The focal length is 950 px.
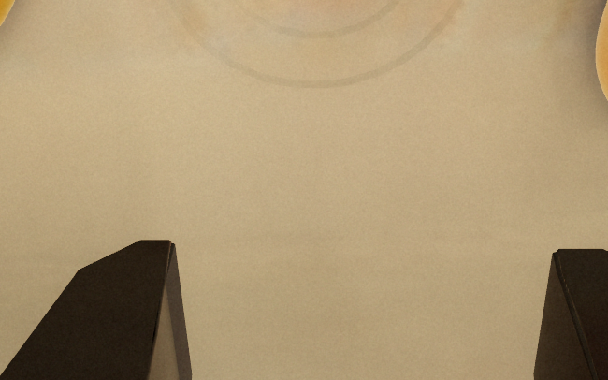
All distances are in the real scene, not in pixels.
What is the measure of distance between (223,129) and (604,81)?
0.249 feet

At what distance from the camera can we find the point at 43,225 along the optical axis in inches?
7.89

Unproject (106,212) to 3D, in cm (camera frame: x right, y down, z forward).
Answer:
(-4.1, 0.5, 20.1)

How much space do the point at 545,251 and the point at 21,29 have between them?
4.82 inches

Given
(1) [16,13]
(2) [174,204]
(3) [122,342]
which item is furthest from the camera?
(2) [174,204]

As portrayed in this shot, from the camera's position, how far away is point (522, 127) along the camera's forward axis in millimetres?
203

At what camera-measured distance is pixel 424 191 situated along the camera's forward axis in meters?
0.208

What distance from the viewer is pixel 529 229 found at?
217 millimetres

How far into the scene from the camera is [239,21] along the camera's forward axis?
0.184m

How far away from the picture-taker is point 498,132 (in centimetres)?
20.3

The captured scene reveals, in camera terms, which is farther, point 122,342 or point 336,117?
point 336,117

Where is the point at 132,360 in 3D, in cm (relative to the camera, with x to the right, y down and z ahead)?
(-1.6, 1.6, 8.8)

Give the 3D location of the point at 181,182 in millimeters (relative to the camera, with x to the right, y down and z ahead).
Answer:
(-25, -1, 199)

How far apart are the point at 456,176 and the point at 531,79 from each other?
0.088 feet

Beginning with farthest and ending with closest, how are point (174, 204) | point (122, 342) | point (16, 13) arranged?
1. point (174, 204)
2. point (16, 13)
3. point (122, 342)

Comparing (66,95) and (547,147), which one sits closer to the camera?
(66,95)

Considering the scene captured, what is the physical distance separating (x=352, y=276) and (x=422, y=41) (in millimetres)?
54

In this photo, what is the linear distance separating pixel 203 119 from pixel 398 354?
0.203 feet

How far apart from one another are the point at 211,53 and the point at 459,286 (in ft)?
0.243

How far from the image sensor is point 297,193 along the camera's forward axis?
0.670 feet

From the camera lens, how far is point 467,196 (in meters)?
0.210

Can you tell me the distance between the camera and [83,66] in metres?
0.183

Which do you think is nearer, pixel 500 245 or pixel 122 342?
pixel 122 342
